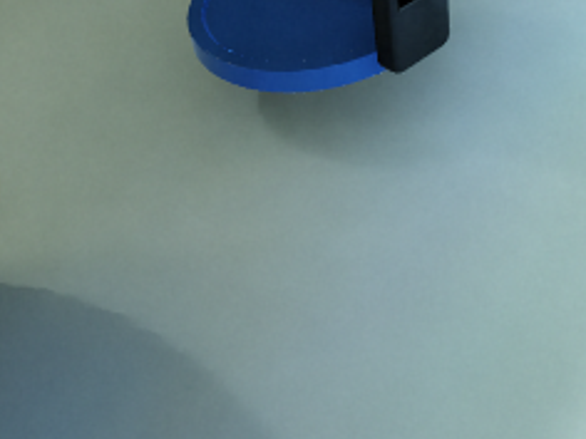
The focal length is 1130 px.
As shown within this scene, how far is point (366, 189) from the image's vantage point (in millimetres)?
312

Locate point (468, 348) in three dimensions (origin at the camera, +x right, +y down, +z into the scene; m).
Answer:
(0.040, 0.030, 0.266)

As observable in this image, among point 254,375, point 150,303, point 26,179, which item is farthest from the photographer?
point 26,179

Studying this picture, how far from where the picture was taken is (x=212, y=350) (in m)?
0.278

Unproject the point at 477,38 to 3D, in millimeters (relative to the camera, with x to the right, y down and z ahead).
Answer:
(56, -55, 353)

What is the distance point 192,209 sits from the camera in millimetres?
318

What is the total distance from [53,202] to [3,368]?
0.063m

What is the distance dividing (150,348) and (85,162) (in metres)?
0.083

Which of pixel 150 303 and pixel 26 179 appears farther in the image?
pixel 26 179

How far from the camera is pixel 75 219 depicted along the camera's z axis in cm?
32.4

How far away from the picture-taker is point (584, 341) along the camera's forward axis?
263 millimetres

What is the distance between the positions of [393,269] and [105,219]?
0.086 metres

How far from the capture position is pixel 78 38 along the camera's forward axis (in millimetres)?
394

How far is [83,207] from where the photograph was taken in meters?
0.327

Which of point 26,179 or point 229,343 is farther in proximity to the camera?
point 26,179

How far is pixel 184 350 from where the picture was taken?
0.917ft

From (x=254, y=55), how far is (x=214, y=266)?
6.4 cm
